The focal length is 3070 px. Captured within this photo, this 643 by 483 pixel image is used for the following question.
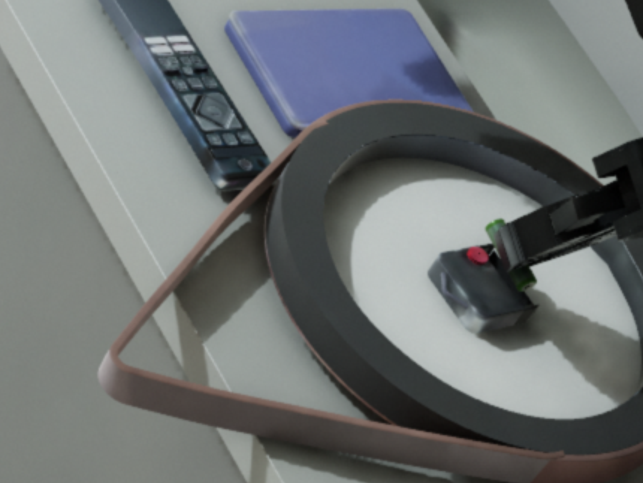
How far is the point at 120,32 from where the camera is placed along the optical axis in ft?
6.72

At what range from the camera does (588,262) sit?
2.09 meters

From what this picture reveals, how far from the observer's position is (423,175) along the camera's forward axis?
81.65 inches

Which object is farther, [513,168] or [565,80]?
[565,80]

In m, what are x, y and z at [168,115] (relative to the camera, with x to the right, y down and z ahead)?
(-0.101, -0.083, 2.026)

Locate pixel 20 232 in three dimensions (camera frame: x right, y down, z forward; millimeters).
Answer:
(-212, -6, 2158)

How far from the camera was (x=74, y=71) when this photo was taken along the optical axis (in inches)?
79.36

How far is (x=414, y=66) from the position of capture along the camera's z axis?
7.076ft

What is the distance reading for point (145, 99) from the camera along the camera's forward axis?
202.8cm

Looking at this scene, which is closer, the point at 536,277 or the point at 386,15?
the point at 536,277

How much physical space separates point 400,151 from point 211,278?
0.20 m

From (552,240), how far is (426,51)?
28.7 cm

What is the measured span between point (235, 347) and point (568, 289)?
0.27 m

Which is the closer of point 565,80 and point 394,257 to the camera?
point 394,257

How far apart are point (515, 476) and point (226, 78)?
0.36m

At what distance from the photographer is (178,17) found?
207.2cm

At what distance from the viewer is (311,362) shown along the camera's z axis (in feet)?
6.30
